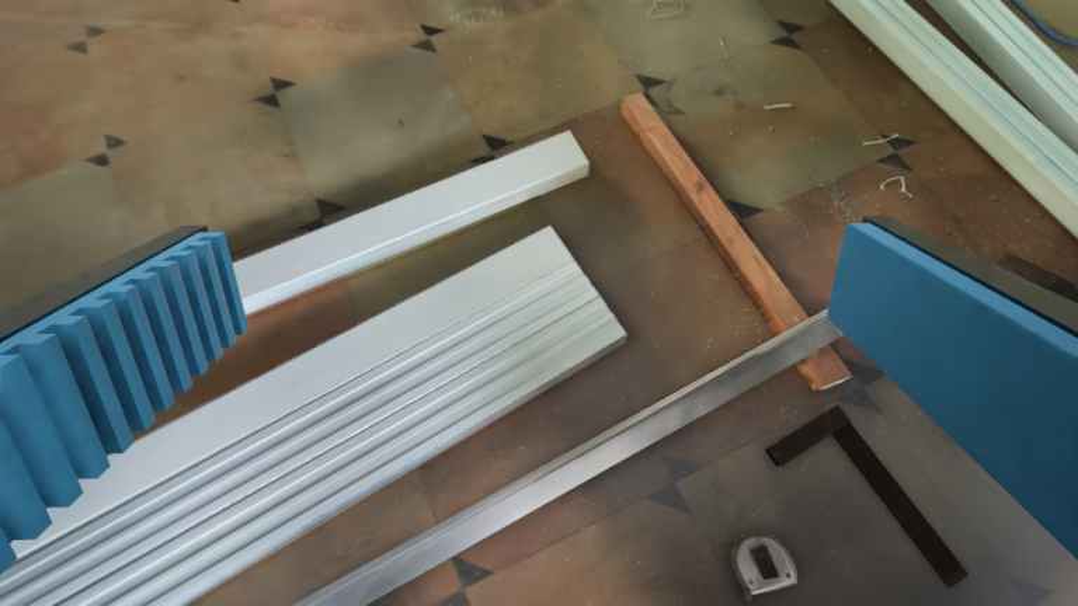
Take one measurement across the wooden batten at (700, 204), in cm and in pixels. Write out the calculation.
Real size: about 47.2 cm
Edge pixels: (622, 98), (792, 328)
Apparent size = sqrt((792 - 622)^2 + (328 - 98)^2) = 286 px
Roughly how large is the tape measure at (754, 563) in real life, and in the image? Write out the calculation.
Real size: about 6.8 cm
Edge pixels: (735, 571), (787, 552)
Apparent size = sqrt((787 - 735)^2 + (571 - 552)^2) = 55 px
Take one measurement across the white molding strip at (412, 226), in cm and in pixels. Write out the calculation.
Real size: about 8.4 cm
Edge pixels: (400, 196), (420, 246)
Apparent size = sqrt((420 - 400)^2 + (246 - 196)^2) = 54 px
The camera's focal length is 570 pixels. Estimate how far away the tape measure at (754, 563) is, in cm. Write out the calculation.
Depth = focal length * real size / apparent size = 570 * 6.8 / 55 = 70.5 cm
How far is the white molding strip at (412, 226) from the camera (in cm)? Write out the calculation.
Depth = focal length * real size / apparent size = 570 * 8.4 / 54 = 88.7 cm
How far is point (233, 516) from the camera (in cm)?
72.3
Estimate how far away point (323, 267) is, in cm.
86.0
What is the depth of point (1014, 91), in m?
1.003
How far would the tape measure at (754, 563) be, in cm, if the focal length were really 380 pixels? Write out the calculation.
Depth = focal length * real size / apparent size = 380 * 6.8 / 55 = 47.0 cm
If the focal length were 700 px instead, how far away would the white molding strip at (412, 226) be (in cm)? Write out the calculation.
Depth = focal length * real size / apparent size = 700 * 8.4 / 54 = 108.9 cm
